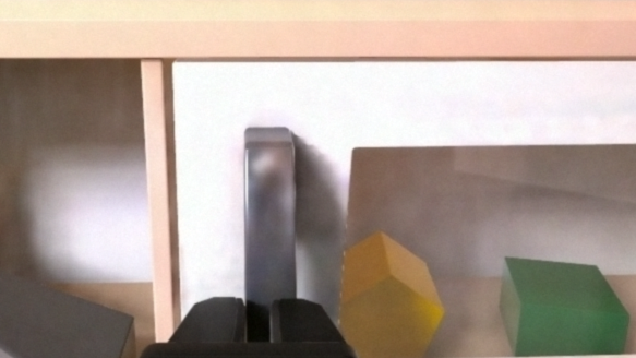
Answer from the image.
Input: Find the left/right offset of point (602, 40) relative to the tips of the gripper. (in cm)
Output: Right by 9.2 centimetres
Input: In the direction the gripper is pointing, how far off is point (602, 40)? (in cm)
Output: 2.8 centimetres
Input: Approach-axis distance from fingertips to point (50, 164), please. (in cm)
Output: 13.0 centimetres
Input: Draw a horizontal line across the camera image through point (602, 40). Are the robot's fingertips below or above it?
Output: Below
